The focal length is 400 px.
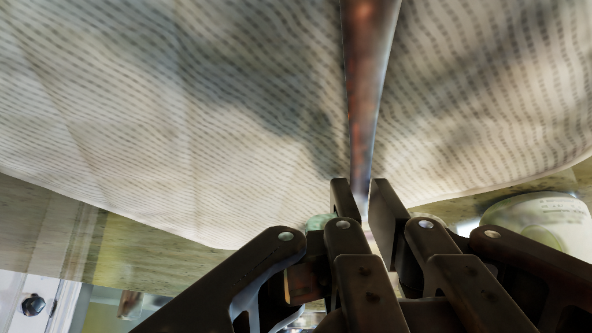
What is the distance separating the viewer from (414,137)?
14.1 centimetres

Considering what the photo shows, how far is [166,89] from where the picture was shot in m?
0.121

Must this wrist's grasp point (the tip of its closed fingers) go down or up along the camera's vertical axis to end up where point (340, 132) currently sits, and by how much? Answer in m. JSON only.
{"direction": "up", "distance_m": 0.026}

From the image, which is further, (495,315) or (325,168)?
(325,168)

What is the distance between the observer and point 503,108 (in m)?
0.125

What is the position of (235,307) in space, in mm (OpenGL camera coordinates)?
(-14, -33, -94)

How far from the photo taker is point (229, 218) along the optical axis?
0.210 meters

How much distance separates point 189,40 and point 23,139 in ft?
0.286

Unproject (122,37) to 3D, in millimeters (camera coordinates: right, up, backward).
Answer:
(-46, 34, -104)

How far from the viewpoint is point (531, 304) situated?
0.385ft

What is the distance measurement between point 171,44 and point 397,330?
0.088 meters

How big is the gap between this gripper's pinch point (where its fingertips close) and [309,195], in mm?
26

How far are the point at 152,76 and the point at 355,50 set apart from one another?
0.060 meters

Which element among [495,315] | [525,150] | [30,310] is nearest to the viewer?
[495,315]

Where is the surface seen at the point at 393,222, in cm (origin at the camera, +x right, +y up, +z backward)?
(3.3, -1.9, -13.3)

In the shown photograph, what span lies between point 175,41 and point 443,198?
0.142 metres

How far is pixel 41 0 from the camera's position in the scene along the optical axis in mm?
94

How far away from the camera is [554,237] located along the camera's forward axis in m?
0.185

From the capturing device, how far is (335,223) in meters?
0.123

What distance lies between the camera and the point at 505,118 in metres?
0.130

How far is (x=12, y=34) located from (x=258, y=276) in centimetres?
9.0

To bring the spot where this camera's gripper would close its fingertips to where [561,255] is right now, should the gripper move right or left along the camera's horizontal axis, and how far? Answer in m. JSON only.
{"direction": "right", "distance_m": 0.046}

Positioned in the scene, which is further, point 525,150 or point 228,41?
point 525,150

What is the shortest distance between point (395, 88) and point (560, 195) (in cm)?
13.3

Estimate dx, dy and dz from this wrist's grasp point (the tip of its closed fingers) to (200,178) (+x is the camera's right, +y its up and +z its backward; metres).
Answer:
(-0.068, 0.009, -0.002)

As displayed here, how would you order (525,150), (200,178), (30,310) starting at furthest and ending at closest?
(30,310), (200,178), (525,150)

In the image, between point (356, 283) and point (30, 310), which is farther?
point (30, 310)
